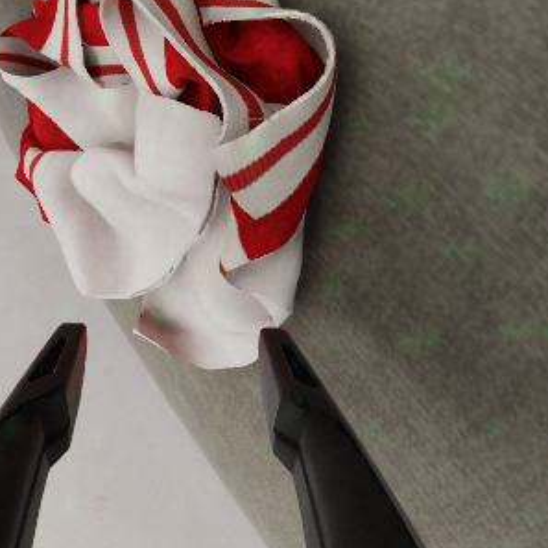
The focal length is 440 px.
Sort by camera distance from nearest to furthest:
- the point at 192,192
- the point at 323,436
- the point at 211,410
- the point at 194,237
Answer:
the point at 323,436, the point at 192,192, the point at 194,237, the point at 211,410

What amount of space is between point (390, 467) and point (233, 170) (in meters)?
0.10

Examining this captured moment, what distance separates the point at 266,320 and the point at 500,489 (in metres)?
0.09

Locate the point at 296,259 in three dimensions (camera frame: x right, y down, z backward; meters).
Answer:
(0.006, -0.004, -0.120)

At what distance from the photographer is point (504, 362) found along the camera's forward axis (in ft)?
0.29

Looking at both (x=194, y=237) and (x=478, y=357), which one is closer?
(x=478, y=357)

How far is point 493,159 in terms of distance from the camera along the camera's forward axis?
0.255ft

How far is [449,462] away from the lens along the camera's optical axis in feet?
0.35

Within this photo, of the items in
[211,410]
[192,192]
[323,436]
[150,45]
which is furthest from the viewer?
[211,410]

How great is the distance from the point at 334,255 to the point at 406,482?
71 millimetres

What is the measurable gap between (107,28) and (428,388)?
0.12 m

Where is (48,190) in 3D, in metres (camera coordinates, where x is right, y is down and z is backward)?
(-0.103, -0.040, -0.183)

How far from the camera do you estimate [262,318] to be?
0.457 feet

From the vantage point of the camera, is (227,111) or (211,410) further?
(211,410)

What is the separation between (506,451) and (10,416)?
10.7 cm

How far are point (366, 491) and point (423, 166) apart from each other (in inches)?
2.52

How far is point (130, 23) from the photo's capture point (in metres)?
0.10

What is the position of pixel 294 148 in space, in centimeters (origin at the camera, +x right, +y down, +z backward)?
(0.5, -2.5, -8.8)

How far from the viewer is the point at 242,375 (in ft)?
0.59

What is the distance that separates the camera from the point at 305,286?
5.14 inches

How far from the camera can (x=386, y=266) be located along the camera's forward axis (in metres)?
0.11

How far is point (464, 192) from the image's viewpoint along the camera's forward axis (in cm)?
8.5
